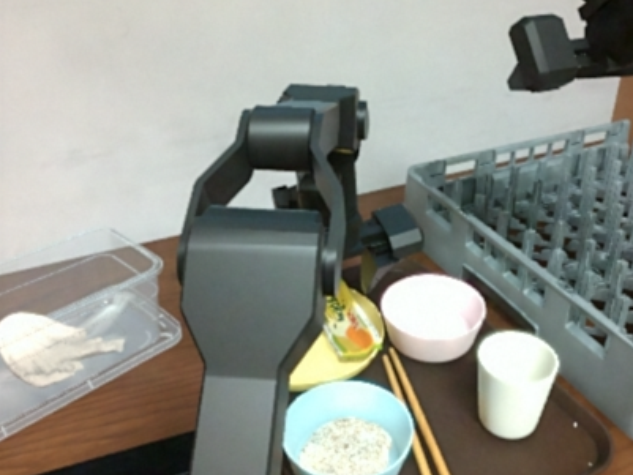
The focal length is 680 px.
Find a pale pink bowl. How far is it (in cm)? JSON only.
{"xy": [447, 308], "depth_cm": 83.5}
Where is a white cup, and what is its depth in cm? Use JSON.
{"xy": [531, 368], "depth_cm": 68.9}
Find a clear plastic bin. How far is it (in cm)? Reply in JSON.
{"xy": [104, 287], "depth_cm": 81.9}
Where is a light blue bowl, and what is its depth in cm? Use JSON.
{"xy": [337, 400], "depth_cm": 66.5}
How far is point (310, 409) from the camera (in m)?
0.652
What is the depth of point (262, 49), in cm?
92.1
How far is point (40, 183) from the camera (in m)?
0.853
